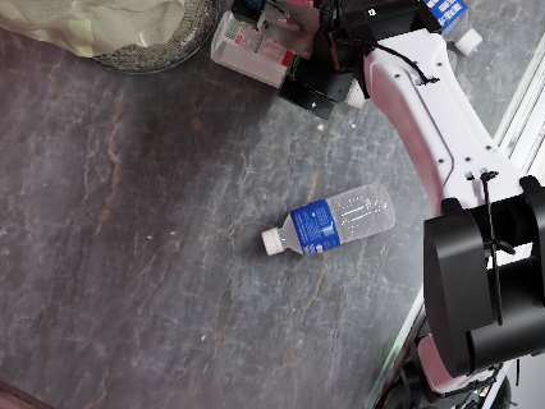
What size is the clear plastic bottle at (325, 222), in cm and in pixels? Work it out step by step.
Actual size: about 14.1 cm
Opposite edges: (280, 238), (391, 201)
Apparent size = sqrt((391 - 280)^2 + (238 - 201)^2) = 117 px
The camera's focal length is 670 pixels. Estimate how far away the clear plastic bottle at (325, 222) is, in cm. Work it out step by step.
Distance from the camera = focal length * actual size / apparent size = 670 * 14.1 / 117 = 80.7 cm
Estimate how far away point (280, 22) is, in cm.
68.2
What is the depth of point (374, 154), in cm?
87.4
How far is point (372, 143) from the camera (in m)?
0.88
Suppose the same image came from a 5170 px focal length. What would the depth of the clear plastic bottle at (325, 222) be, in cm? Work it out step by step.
Distance from the camera = focal length * actual size / apparent size = 5170 * 14.1 / 117 = 623.1 cm
